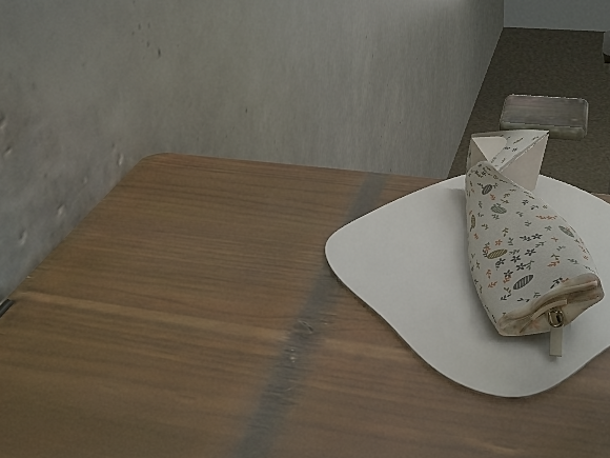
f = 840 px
Please compute the straight-line distance between the point at (555,110) and the white patterned pen bag at pixel (550,277). (in millimetres) Number only. 375
In this picture, how far from the camera is the point at (368,108), in millimetres? Number only. 1503
Do you think the point at (6,63) or the point at (451,374) is closer to the camera? point at (451,374)
Which one is closer up, the point at (555,110) or the white patterned pen bag at pixel (550,277)? white patterned pen bag at pixel (550,277)
Where along the depth axis is the point at (161,182), counting from the camera, in millimetres? Number only. 741
